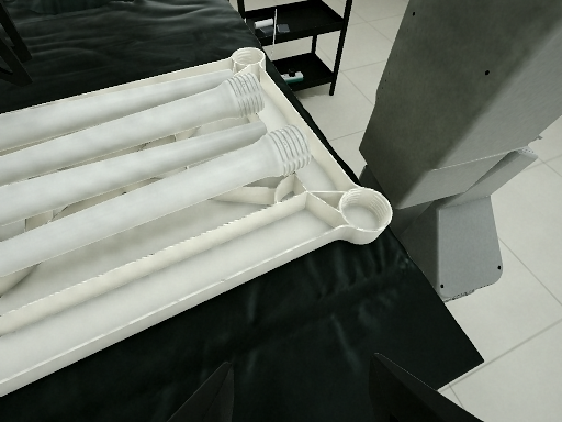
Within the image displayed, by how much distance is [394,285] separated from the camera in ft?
0.901

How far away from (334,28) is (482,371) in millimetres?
1651

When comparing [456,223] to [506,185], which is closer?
[456,223]

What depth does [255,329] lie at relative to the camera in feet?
0.825

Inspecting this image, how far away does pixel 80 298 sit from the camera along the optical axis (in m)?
0.255

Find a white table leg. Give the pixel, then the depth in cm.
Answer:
[226,100], 32.1 cm

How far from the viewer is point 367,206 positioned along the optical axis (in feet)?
1.046

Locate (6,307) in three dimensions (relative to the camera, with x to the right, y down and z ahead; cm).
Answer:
(-29.1, 10.2, 26.0)

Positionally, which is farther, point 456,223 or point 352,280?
point 456,223

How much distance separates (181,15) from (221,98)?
475 millimetres

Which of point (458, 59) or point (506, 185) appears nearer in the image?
point (458, 59)

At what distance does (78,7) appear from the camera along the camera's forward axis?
0.618 meters

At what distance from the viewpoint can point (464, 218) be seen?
2.134 ft

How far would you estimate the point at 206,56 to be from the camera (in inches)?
20.29

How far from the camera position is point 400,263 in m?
0.288

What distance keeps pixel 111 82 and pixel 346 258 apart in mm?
531

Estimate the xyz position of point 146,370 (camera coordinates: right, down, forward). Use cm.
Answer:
(-12.8, 15.1, 23.3)

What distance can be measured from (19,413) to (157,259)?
0.167 meters
